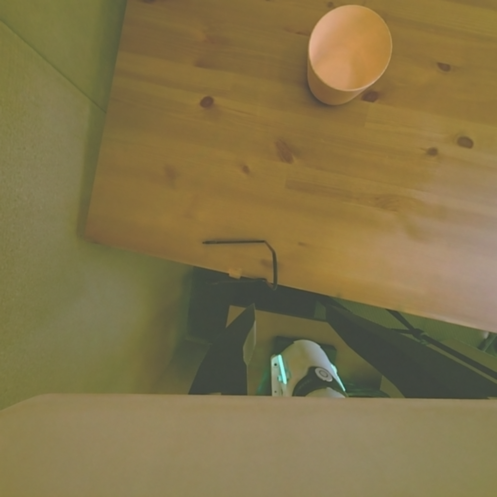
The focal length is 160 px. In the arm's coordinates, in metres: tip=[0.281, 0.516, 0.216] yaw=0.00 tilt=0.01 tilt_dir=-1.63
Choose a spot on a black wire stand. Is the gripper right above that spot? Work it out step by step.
Black wire stand: at (274, 286)
Going straight down, the gripper lands at: (268, 273)
Gap right in the image ≈ -0.007 m (measured in the arm's xy plane; from this camera angle, the point appears right of the landing spot)
Gap up in the image ≈ 0.010 m (measured in the arm's xy plane; from this camera angle, the point appears below the landing spot)
Image right, in the arm's axes = (cos(yaw), sin(yaw)) = (cos(0.00), sin(0.00)) = (1.000, 0.000)
Image up, in the arm's axes = (-sin(yaw), cos(yaw)) = (0.000, 1.000)
Move = gap right × image right + gap up × image up = -0.007 × (1.000, 0.000) + 0.010 × (0.000, 1.000) = (-0.007, 0.010) m
Target = tip + move = (0.281, 0.516) + (-0.007, 0.010) = (0.274, 0.526) m
Distance to move = √((-0.007)² + 0.010²) = 0.012 m
Lined up (within 0.02 m)? 0.012 < 0.02, so yes
